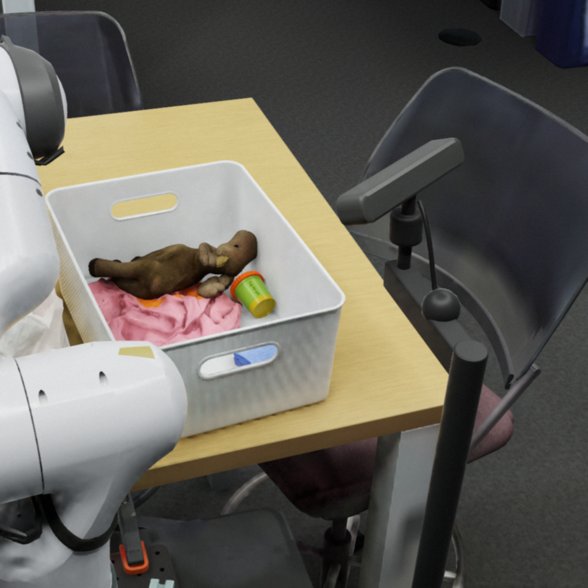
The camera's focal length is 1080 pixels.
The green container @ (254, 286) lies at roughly five feet from the camera.
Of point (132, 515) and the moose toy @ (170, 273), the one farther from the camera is the moose toy @ (170, 273).
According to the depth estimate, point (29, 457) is three feet from the camera.
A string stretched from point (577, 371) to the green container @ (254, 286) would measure six feet.
